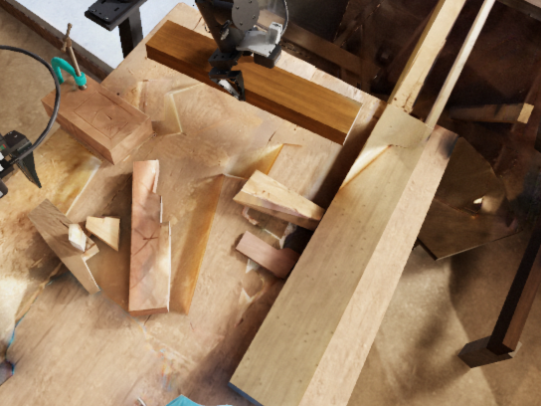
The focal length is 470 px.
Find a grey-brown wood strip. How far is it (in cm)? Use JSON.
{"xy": [59, 239], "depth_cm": 84.8}
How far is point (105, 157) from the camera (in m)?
0.96
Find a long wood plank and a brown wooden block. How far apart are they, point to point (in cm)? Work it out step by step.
Long wood plank: at (393, 140), depth: about 98.4 cm
Brown wooden block: at (115, 120), depth: about 94.9 cm
Gap in the image plane: about 57.0 cm
Depth gap = 98.4 - 94.9 = 3.5 cm
Total distance = sqrt(gap in the image plane^2 + depth gap^2) = sqrt(57.0^2 + 3.5^2) = 57.1 cm
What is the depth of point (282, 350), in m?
0.77
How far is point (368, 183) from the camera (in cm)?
93.0
